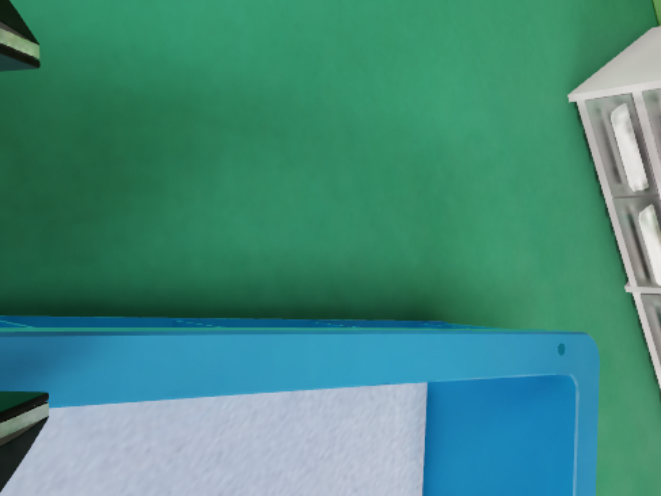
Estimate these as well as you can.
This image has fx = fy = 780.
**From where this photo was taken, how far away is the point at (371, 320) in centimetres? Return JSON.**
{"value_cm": 42.4}

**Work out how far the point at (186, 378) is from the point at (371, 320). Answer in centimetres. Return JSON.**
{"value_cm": 20.1}

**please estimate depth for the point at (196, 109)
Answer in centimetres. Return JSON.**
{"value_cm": 35.2}

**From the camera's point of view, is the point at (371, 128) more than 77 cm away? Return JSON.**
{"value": false}

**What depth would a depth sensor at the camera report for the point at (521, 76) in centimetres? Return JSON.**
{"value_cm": 51.6}

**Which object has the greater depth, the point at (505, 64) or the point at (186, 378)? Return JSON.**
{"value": "point at (505, 64)"}

